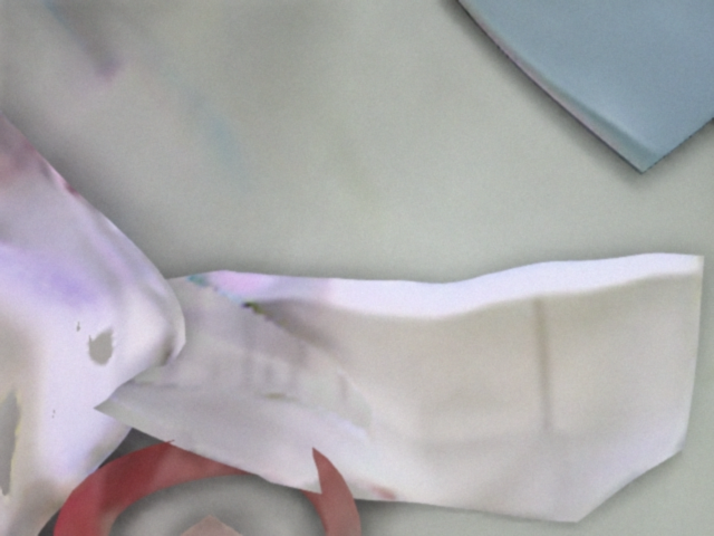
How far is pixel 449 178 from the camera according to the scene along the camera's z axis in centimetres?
40.9

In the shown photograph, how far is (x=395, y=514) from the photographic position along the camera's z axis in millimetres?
399

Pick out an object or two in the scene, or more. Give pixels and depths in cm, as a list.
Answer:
- folded white offcut [505, 371]: 39.9 cm

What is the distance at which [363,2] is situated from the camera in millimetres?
415

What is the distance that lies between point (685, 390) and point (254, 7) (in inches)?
4.75

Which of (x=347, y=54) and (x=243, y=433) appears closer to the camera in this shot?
(x=243, y=433)

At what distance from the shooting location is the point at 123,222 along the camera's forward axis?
0.411m

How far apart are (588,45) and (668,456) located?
86mm

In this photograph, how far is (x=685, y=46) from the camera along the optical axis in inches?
15.96

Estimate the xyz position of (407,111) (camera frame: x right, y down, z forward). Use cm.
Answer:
(1.1, -3.3, 41.1)

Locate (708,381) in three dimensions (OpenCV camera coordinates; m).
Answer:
(0.072, 0.023, 0.400)

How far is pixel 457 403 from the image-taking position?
0.400 metres

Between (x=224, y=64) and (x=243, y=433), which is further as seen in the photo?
(x=224, y=64)

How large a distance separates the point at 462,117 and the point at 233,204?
0.051m

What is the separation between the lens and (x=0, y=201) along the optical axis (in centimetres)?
38.6

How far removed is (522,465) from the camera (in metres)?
0.398
